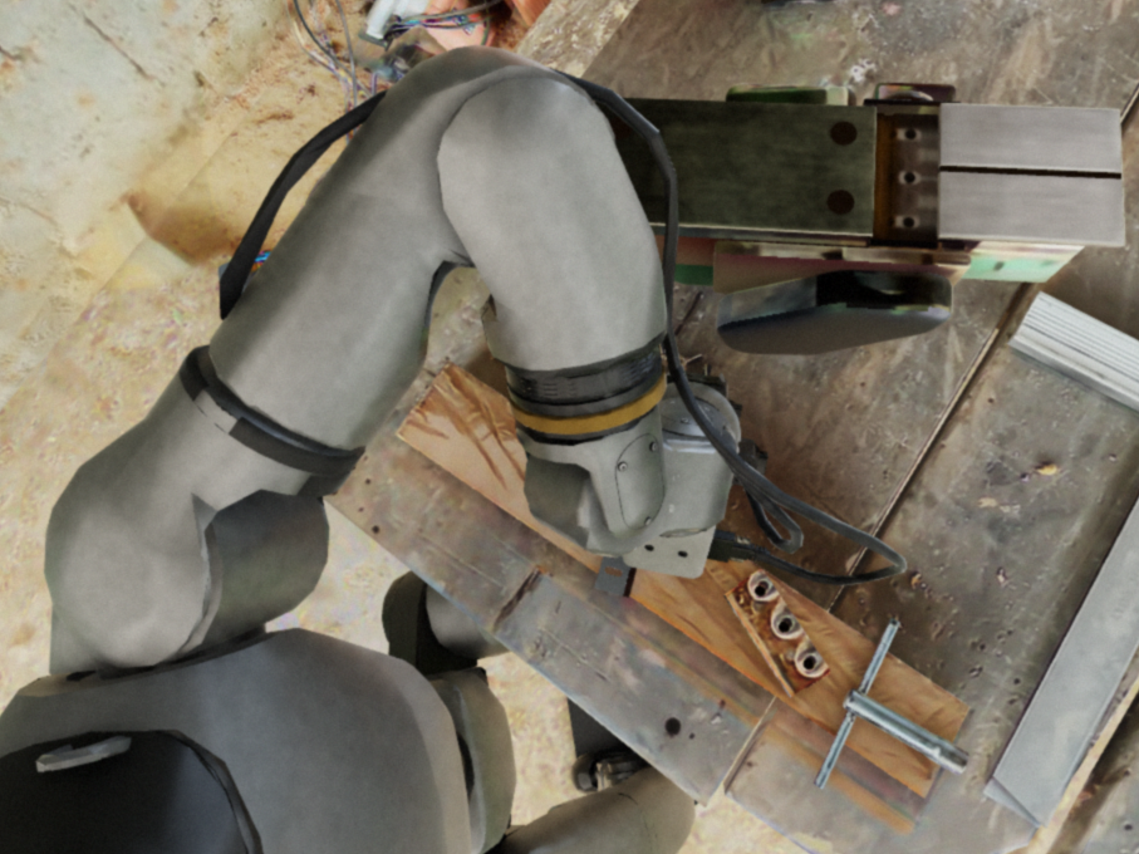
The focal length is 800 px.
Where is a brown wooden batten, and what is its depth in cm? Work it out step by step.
Location: (703, 602)
Opposite edges: (728, 663), (783, 582)
Size in pixels = sqrt((783 - 728)**2 + (663 - 582)**2) = 98 px
Physical size ~ 6.1 cm
Distance = focal length * physical size / size in pixels = 800 * 6.1 / 98 = 49.8 cm
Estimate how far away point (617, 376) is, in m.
0.290
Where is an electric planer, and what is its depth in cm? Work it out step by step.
Location: (917, 191)
Opposite edges: (870, 97), (880, 342)
Size in pixels = sqrt((880 - 870)**2 + (342 - 97)**2) = 245 px
Physical size ~ 13.3 cm
Distance = focal length * physical size / size in pixels = 800 * 13.3 / 245 = 43.4 cm
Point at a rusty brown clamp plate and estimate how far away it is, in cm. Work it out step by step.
Location: (784, 641)
Opposite edges: (742, 581), (811, 685)
Size in pixels = sqrt((811 - 742)**2 + (685 - 581)**2) = 125 px
Physical size ~ 7.4 cm
Distance = focal length * physical size / size in pixels = 800 * 7.4 / 125 = 47.4 cm
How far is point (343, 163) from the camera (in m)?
0.253
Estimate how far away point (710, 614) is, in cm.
50.5
